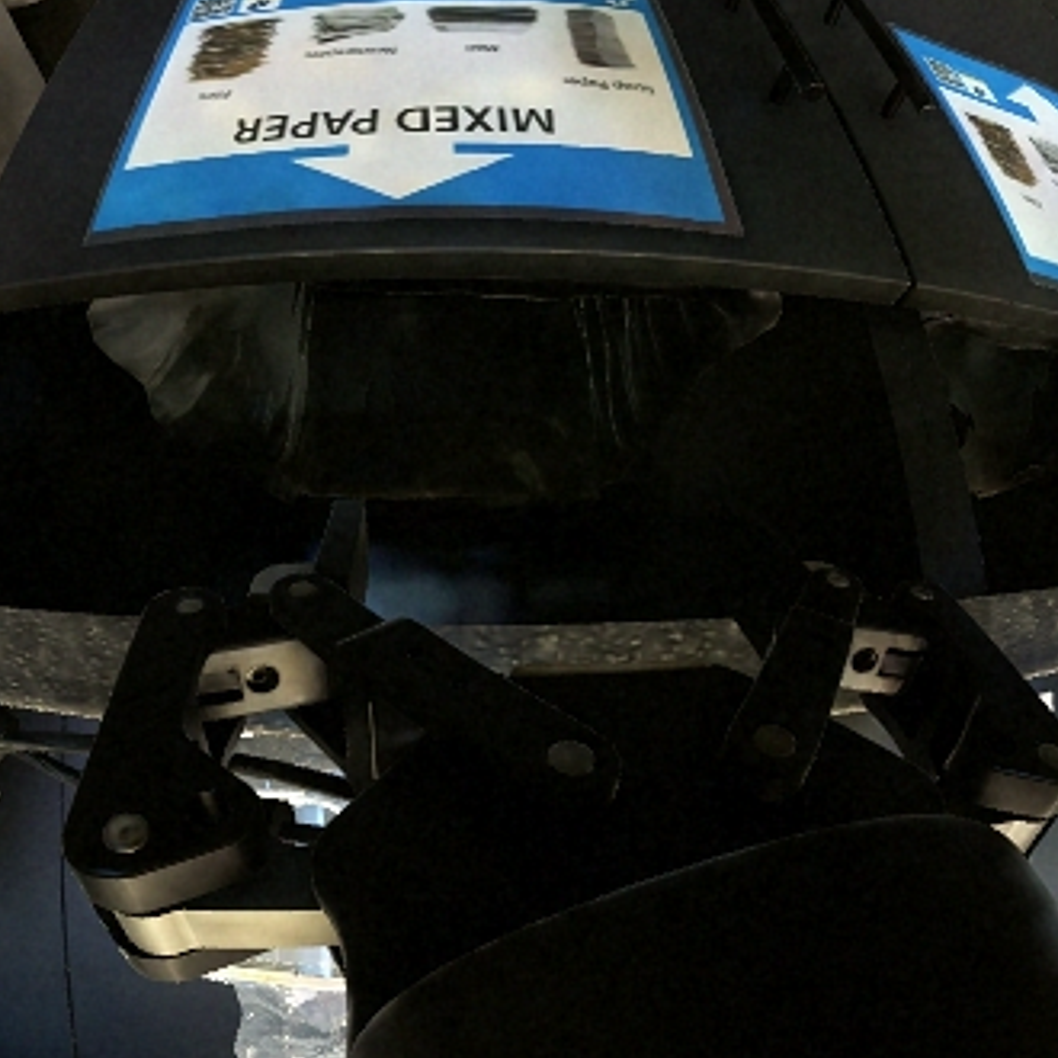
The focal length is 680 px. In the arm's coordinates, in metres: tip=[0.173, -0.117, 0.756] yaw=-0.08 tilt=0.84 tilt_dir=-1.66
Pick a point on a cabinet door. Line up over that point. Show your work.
Cabinet door: pixel (466, 30)
Where the gripper would land: above the picture
Gap right in the picture ≈ -0.010 m
Gap up in the picture ≈ -0.043 m
Picture right, in the arm's axes = (cos(yaw), sin(yaw)) = (cos(-0.08), sin(-0.08)) = (0.997, -0.080)
Picture up, in the arm's axes = (-sin(yaw), cos(yaw)) = (0.080, 0.997)
Move = gap right × picture right + gap up × picture up = -0.010 × (0.997, -0.080) + (-0.043) × (0.080, 0.997) = (-0.013, -0.042) m
Target = tip + move = (0.173, -0.117) + (-0.013, -0.042) = (0.160, -0.159) m
Length of the move = √((-0.013)² + (-0.042)²) = 0.044 m
Lined up already (within 0.02 m)? 0.044 ≥ 0.02, so no
